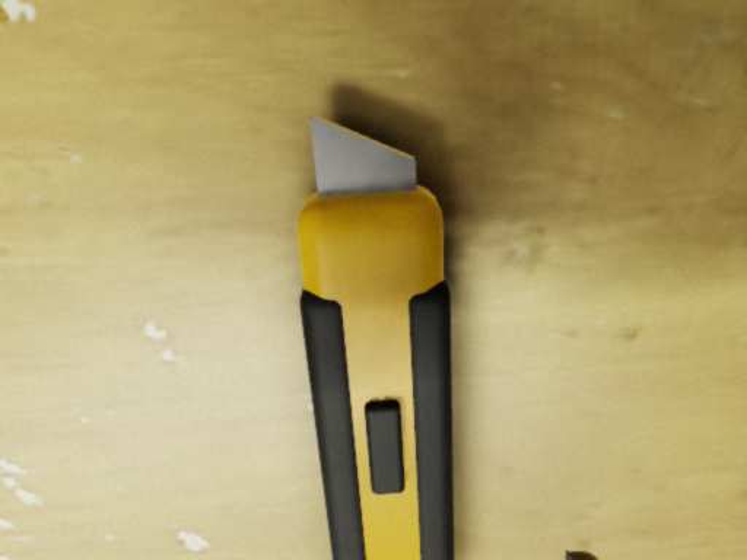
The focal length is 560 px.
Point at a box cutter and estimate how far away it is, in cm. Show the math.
Position in the image: (384, 299)
Edge pixels: (305, 339), (450, 334)
Size in pixels = √((450 - 305)² + (339 - 334)²) = 145 px
True size ≈ 3.1 cm
Depth = focal length · true size / size in pixels = 560 · 3.1 / 145 = 12.0 cm
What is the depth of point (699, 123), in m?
0.118
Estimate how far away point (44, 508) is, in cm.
15.7
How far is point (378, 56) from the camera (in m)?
0.113
